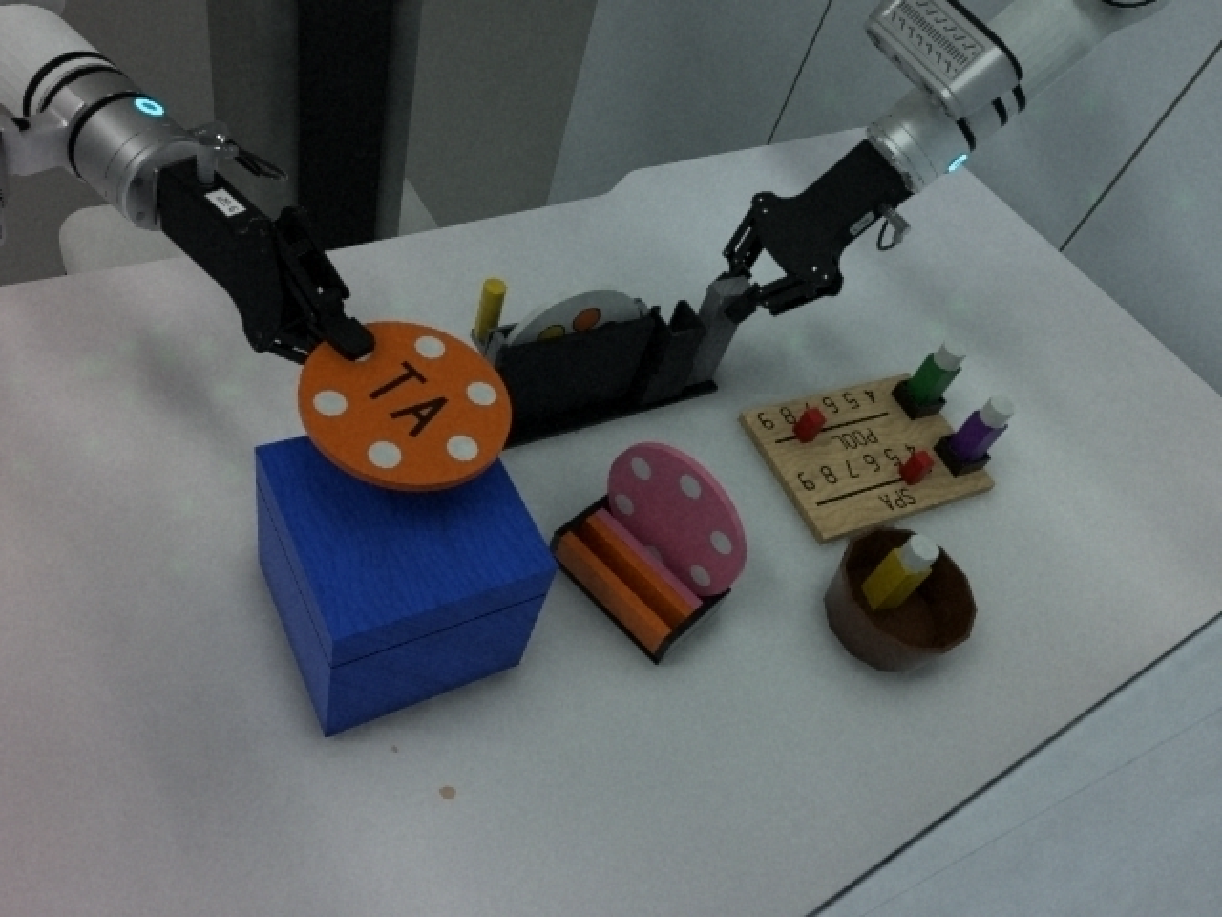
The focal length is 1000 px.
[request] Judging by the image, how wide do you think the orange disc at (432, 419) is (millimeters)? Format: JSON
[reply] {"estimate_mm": 103}
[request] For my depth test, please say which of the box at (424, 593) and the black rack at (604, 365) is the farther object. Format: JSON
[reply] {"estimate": "black rack"}
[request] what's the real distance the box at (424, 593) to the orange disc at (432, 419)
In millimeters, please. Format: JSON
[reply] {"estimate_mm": 84}
